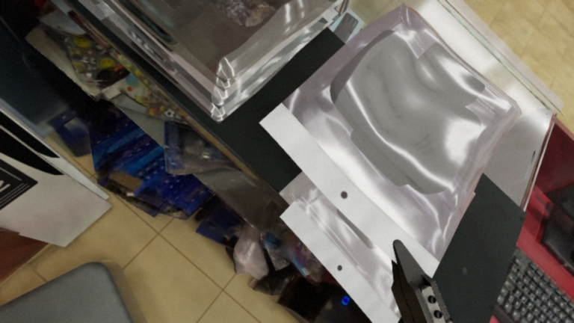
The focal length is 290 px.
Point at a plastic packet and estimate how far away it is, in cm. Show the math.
Pixel: (426, 113)
Opposite edges: (325, 62), (471, 196)
Size in pixels = sqrt((471 - 325)^2 + (196 - 62)^2) = 198 px
Physical size: about 17.3 cm
Distance from the camera = focal length * physical size / size in pixels = 290 * 17.3 / 198 = 25.3 cm
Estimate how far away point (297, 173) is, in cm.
37.3
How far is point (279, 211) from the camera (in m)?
0.872
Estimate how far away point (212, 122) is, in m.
0.358
